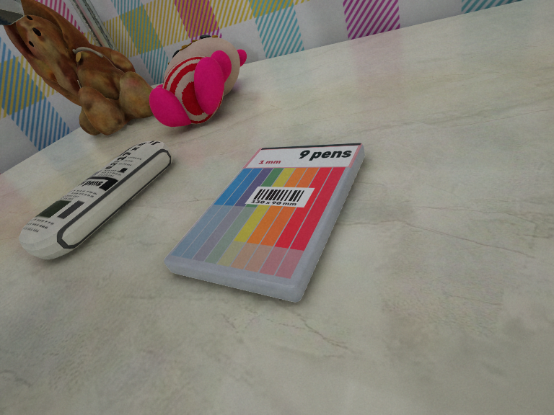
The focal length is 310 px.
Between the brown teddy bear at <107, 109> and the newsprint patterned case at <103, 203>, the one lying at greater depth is the brown teddy bear.
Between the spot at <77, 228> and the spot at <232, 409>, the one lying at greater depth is the spot at <77, 228>.
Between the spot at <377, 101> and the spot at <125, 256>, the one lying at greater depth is the spot at <377, 101>.
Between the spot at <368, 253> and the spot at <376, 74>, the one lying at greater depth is the spot at <376, 74>.
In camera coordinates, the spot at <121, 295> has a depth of 8.2 inches.
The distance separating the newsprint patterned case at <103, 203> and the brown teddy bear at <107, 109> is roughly 12.3 inches.
